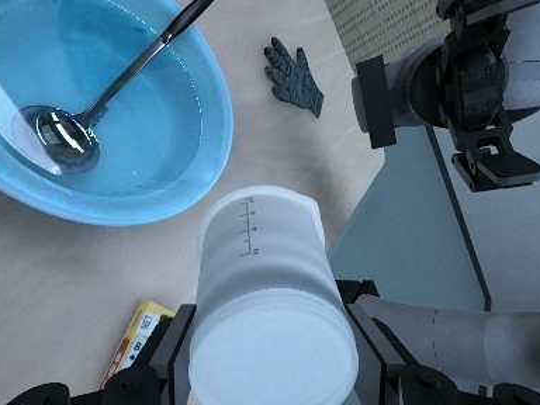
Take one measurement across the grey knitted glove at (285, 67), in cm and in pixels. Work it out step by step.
Real span ≈ 14.9 cm
Endpoints: (272, 37), (305, 109)
Span in pixels = √((305 - 272)² + (109 - 37)²) = 79 px
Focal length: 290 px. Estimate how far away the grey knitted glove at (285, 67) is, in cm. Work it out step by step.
Depth = focal length × real span / span in pixels = 290 × 14.9 / 79 = 54.7 cm
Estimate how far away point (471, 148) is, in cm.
21.3
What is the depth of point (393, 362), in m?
0.077
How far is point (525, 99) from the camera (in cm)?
31.9
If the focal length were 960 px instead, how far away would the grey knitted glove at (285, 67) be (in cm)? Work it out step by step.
Depth = focal length × real span / span in pixels = 960 × 14.9 / 79 = 181.1 cm
